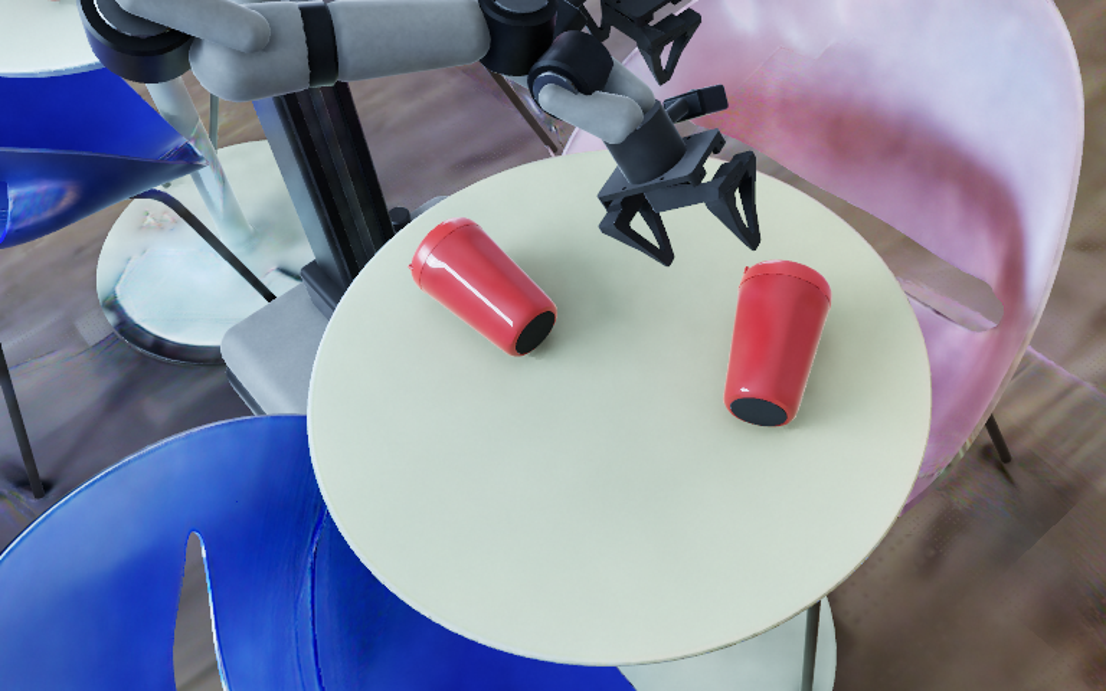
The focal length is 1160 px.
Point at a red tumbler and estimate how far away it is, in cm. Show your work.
Position in the image: (787, 328)
Edge pixels: (752, 424), (789, 276)
Apparent size = sqrt((789 - 752)^2 + (424 - 276)^2) = 153 px
True size ≈ 13.8 cm
Distance = focal length * true size / apparent size = 1160 * 13.8 / 153 = 104.6 cm
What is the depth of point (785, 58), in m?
1.432
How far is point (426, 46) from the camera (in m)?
0.897
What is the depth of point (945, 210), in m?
1.430
